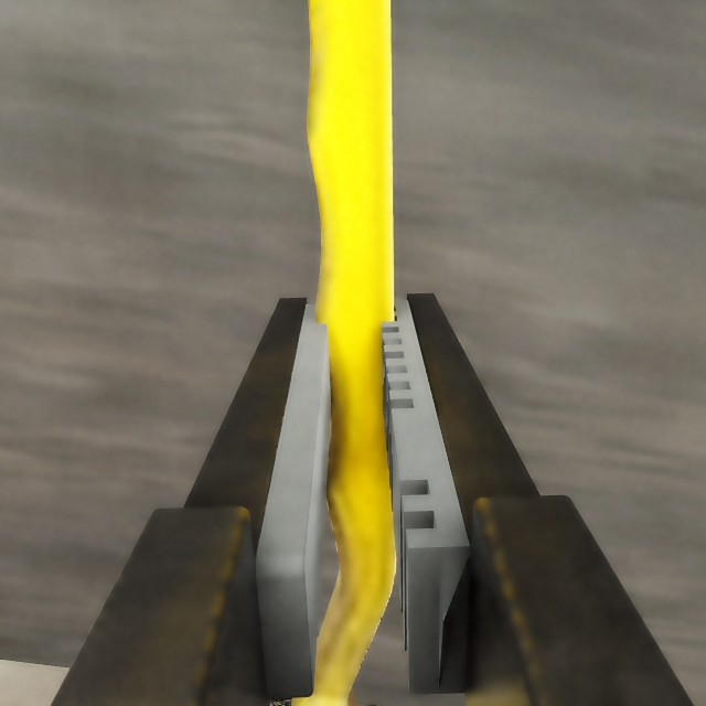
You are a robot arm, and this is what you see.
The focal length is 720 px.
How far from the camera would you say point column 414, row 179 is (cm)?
Roughly 15.9 cm.
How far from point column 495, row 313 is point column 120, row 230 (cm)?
Close to 8.9 cm.
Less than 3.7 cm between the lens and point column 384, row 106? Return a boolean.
false
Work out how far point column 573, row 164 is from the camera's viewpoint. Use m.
About 0.158 m from the camera.
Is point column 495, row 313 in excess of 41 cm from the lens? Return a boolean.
false
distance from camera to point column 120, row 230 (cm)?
Roughly 16.3 cm.
